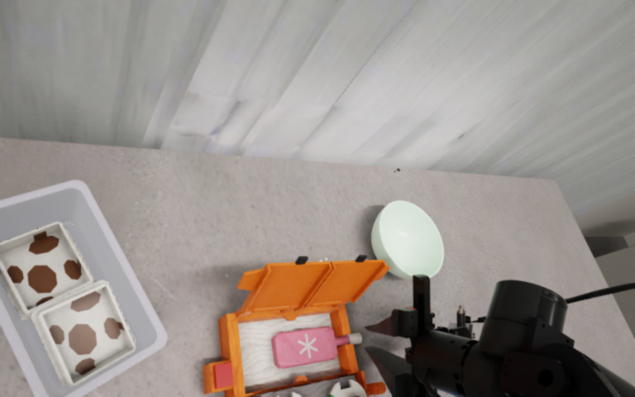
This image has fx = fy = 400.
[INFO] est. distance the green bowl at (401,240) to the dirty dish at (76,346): 47.6cm
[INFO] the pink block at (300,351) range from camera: 47.8cm
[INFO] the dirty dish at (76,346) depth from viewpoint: 38.0cm
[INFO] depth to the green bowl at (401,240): 67.3cm
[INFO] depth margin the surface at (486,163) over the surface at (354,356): 40.4cm
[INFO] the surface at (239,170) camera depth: 57.6cm
